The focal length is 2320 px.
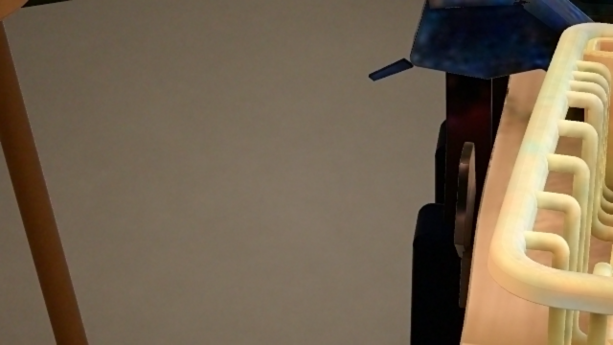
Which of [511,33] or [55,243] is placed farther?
[55,243]

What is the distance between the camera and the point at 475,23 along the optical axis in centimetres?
71.3

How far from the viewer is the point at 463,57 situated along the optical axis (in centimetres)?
72.0

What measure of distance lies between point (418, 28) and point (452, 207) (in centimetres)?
7.1

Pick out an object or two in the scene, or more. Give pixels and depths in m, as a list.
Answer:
- stool (40, 211): 1.548 m

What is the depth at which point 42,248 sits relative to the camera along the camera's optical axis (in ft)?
5.134

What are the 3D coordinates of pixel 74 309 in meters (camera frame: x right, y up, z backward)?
(-0.160, -0.094, -1.602)

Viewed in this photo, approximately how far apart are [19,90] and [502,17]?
0.826m

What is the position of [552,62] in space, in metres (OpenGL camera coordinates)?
(0.071, 0.032, -0.669)

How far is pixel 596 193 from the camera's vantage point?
2.156 feet

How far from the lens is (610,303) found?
1.764 feet

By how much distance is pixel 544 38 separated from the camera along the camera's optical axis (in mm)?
712

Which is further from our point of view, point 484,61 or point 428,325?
point 428,325

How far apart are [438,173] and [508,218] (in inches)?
9.44

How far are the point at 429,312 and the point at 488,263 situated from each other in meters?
0.222

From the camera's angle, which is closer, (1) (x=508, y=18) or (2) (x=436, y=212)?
(1) (x=508, y=18)

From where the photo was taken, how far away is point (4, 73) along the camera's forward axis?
148.2 cm

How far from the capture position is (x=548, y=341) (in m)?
0.572
